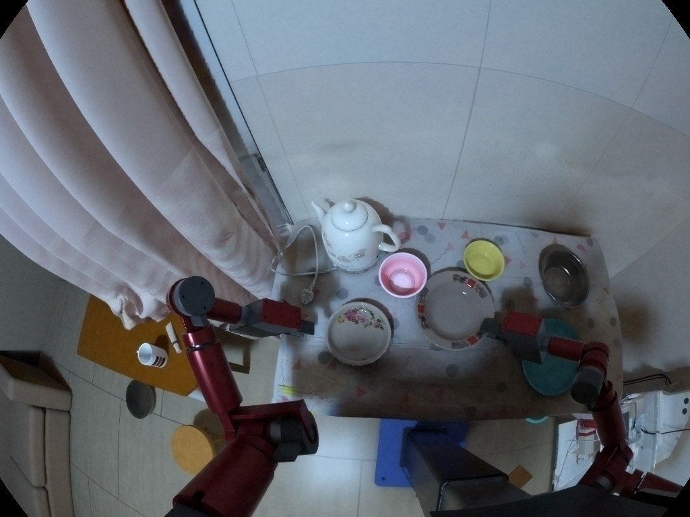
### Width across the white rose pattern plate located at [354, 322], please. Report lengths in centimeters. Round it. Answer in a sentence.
The estimated width of the white rose pattern plate located at [354, 322] is 16 cm.

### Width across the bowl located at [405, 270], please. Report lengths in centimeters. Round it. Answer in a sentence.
The estimated width of the bowl located at [405, 270] is 12 cm.

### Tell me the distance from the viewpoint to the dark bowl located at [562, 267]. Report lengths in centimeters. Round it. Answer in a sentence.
The camera sees the dark bowl located at [562, 267] at a depth of 67 cm.

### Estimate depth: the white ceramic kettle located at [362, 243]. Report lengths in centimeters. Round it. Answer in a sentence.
From the viewpoint of this photo, the white ceramic kettle located at [362, 243] is 64 cm away.

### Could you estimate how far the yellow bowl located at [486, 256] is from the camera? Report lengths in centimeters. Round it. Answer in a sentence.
From the viewpoint of this photo, the yellow bowl located at [486, 256] is 72 cm away.

